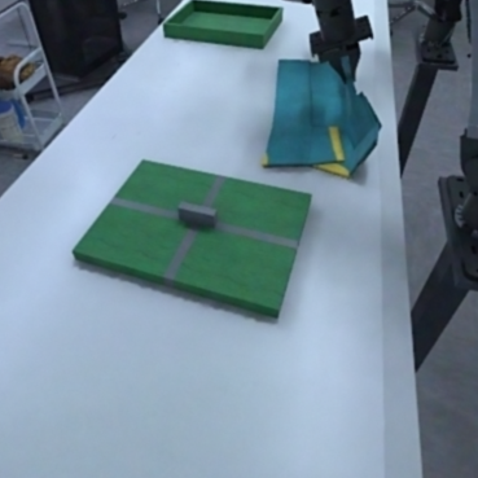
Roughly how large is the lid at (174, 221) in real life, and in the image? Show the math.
True span ≈ 29.6 cm
Edges: (108, 203), (295, 256)
Apparent span = √((295 − 108)² + (256 − 203)²) = 194 px
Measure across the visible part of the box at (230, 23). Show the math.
True span ≈ 30.3 cm
Edges: (168, 18), (277, 28)
Apparent span = √((277 − 168)² + (28 − 18)²) = 109 px
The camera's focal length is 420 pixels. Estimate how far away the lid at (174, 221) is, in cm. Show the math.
Distance = focal length × true span ÷ apparent span = 420 × 29.6 ÷ 194 = 64.1 cm
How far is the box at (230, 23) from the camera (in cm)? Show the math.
Distance = focal length × true span ÷ apparent span = 420 × 30.3 ÷ 109 = 116.8 cm
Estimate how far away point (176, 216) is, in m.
0.632
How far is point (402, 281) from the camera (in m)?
0.576
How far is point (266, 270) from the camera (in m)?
0.555
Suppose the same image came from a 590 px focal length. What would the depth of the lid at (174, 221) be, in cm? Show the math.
Distance = focal length × true span ÷ apparent span = 590 × 29.6 ÷ 194 = 90.0 cm
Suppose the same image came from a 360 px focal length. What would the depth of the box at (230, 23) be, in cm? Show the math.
Distance = focal length × true span ÷ apparent span = 360 × 30.3 ÷ 109 = 100.1 cm
